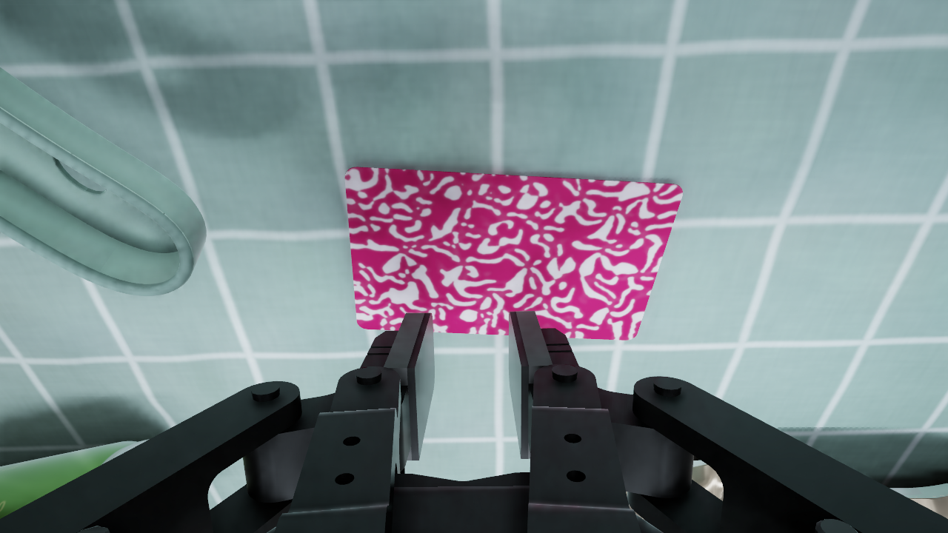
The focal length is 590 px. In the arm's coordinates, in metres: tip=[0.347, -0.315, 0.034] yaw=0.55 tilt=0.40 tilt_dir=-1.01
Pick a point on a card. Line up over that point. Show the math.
Card: pixel (541, 223)
Spot straight below the gripper: (470, 297)
Gap right in the picture ~ 0.019 m
Gap up in the picture ~ 0.026 m
Picture right, in the arm's axes = (cos(yaw), sin(yaw)) = (cos(0.55), sin(0.55)) = (0.853, 0.523)
Picture up, in the arm's axes = (-sin(yaw), cos(yaw)) = (-0.523, 0.853)
Move = gap right * picture right + gap up * picture up = 0.019 * (0.853, 0.523) + 0.026 * (-0.523, 0.853) = (0.003, 0.032) m
Goal = tip + move = (0.347, -0.315) + (0.003, 0.032) = (0.350, -0.283) m
Distance to move = sqrt(0.003**2 + 0.032**2) = 0.032 m
Already lined up (within 0.02 m)? 0.032 >= 0.02, so no
